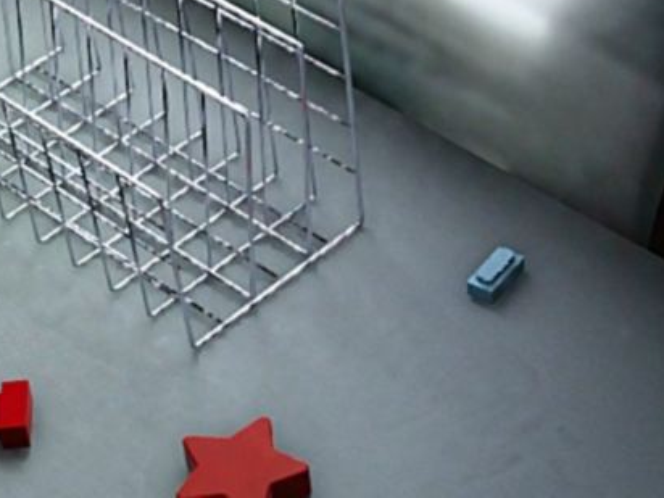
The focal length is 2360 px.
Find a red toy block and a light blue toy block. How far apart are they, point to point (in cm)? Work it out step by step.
Red toy block: pixel (2, 426), depth ≈ 110.8 cm
Light blue toy block: pixel (502, 265), depth ≈ 117.0 cm
Gap across the image ≈ 24.9 cm
Depth gap = 117.0 - 110.8 = 6.2 cm
Distance = √(gap across the image² + depth gap²) = √(24.9² + 6.2²) = 25.7 cm
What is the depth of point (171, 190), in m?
1.254
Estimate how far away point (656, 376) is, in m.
1.121
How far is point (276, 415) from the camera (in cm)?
112.1
